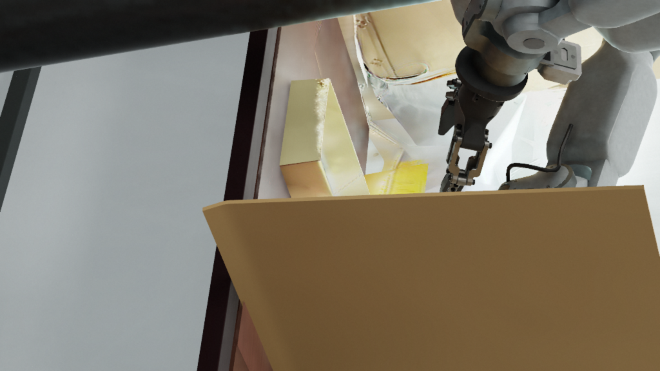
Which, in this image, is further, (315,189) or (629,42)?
(315,189)

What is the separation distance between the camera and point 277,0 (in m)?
2.651

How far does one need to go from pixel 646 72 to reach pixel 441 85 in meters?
0.466

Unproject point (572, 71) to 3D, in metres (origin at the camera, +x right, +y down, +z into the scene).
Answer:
(0.253, -0.119, 2.434)

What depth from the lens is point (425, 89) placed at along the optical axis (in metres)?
3.317

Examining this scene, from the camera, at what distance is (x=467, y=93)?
2.485m

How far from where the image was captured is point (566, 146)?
2.869m

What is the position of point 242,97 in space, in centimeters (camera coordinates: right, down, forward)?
(-10.5, -10.5, 277.9)

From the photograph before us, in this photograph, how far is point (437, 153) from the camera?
3.297 metres

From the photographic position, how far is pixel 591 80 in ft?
9.545

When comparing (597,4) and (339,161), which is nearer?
(597,4)

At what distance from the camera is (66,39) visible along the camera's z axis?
8.884 feet

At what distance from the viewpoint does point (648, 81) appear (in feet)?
9.540

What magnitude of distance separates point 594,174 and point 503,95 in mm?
415

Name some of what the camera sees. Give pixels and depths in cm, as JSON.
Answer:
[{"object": "tray", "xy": [316, 173], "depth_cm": 281.1}]

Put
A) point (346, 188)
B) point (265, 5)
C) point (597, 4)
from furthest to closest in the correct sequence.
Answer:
point (346, 188), point (265, 5), point (597, 4)

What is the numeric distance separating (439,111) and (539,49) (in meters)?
0.905

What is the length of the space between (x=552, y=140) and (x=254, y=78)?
383mm
